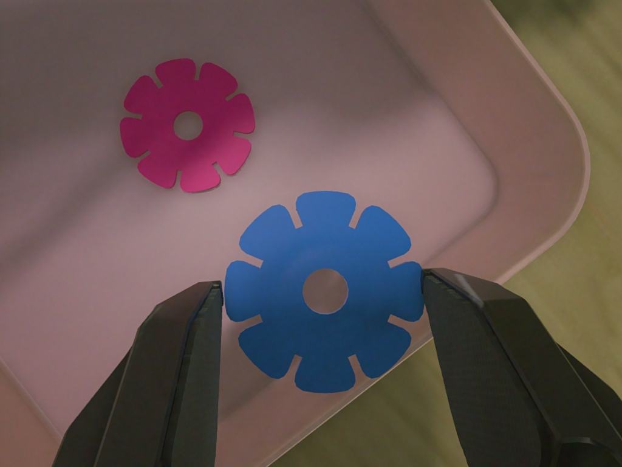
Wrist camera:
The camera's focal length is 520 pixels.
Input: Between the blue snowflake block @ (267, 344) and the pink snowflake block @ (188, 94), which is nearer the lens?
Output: The blue snowflake block
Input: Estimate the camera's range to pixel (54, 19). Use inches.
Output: 6.5 in
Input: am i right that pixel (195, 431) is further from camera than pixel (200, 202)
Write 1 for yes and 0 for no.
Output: 0
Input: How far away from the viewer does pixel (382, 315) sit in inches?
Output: 4.3 in
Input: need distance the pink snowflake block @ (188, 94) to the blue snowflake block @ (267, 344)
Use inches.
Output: 3.6 in
